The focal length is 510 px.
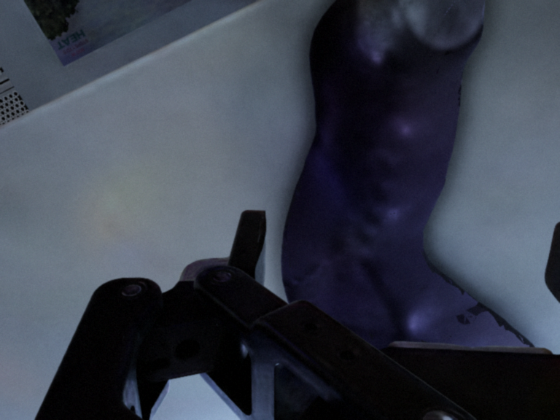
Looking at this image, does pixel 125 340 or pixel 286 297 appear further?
pixel 286 297

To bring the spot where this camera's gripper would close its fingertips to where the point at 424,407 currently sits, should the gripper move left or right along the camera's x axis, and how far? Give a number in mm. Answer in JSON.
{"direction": "left", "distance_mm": 19}

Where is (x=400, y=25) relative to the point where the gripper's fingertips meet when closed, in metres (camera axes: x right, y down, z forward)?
(0.009, -0.078, 0.033)

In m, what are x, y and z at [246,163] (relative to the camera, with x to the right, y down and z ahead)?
(-0.018, -0.024, 0.264)

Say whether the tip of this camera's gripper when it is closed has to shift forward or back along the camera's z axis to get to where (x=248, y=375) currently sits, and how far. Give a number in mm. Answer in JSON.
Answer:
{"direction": "back", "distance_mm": 53}

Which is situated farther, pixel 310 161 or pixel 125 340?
pixel 310 161

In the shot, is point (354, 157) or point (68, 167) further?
point (68, 167)

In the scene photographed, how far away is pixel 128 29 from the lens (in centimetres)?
40.1

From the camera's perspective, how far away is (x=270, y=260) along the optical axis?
0.941 ft

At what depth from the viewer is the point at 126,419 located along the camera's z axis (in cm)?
7.6

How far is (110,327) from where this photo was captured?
96mm

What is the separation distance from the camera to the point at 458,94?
23.3cm

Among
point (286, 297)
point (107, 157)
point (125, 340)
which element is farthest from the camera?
point (286, 297)

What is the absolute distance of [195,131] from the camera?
0.26 m

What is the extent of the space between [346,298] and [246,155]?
0.299ft

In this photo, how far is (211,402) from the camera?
332mm

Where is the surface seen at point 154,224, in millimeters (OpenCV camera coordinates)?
(-69, 8, 280)

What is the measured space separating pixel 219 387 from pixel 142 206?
0.18 meters

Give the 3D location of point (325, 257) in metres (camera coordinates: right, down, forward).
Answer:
(0.023, 0.024, 0.260)

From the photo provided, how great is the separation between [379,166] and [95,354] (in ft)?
0.57

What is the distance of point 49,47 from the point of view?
41.0cm

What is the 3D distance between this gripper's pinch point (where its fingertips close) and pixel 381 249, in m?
0.09

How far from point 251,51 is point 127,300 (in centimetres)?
16.6

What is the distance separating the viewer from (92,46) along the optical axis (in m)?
0.41

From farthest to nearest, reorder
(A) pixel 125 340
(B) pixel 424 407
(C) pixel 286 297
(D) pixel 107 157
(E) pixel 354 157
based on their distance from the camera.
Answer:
(C) pixel 286 297 → (D) pixel 107 157 → (E) pixel 354 157 → (A) pixel 125 340 → (B) pixel 424 407

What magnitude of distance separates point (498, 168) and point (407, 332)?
0.320ft

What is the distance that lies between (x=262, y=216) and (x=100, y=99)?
145mm
